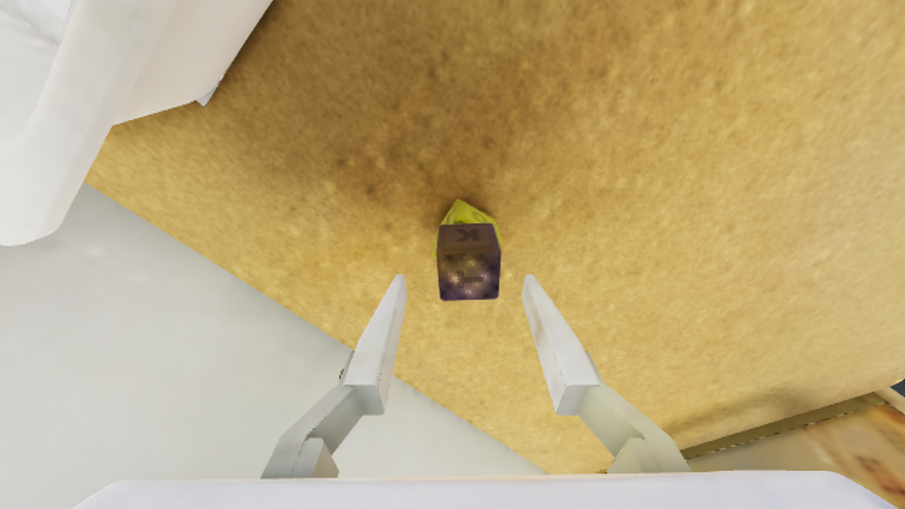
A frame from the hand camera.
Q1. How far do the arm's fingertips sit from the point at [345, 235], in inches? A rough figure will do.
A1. 5 inches

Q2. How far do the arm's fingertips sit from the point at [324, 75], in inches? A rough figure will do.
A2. 6 inches

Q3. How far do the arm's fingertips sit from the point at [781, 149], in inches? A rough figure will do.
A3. 10 inches

